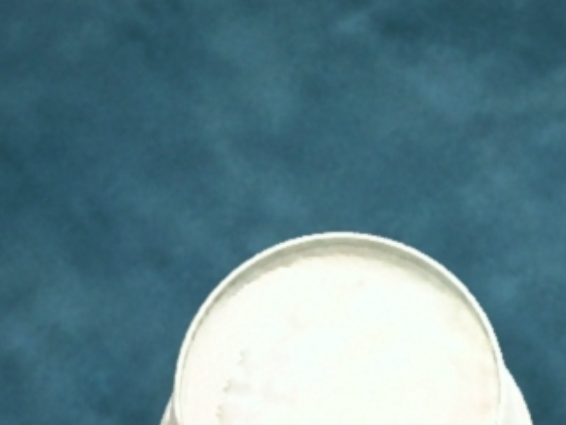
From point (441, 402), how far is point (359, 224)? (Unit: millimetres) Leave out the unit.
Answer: 102
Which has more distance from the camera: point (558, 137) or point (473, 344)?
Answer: point (558, 137)
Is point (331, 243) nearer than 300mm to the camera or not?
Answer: No
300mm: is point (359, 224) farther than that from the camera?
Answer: Yes
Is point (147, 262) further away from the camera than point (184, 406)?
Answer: Yes
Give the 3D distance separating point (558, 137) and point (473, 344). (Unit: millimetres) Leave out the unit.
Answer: 107
